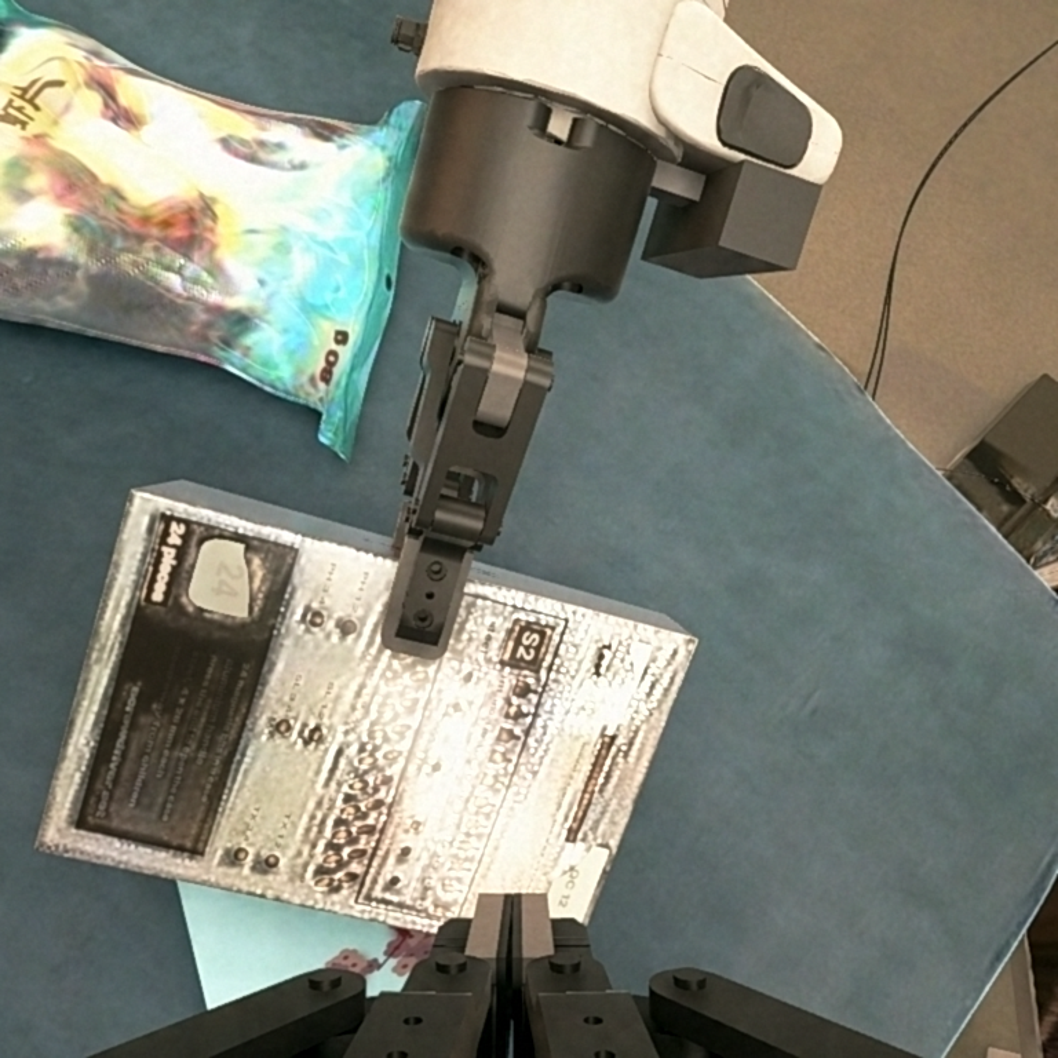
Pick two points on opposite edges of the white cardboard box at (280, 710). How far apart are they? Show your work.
Actual span ≈ 18.7 cm
Edges: (85, 658), (633, 805)
Span in pixels = √((633 − 85)² + (805 − 658)²) = 567 px
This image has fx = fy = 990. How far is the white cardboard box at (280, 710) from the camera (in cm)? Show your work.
Depth = focal length × actual span ÷ span in pixels = 990 × 18.7 ÷ 567 = 32.7 cm
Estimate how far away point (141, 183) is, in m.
0.411
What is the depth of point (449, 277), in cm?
48.1
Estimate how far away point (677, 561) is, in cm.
46.3
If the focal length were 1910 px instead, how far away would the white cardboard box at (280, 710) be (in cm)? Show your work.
Depth = focal length × actual span ÷ span in pixels = 1910 × 18.7 ÷ 567 = 63.0 cm
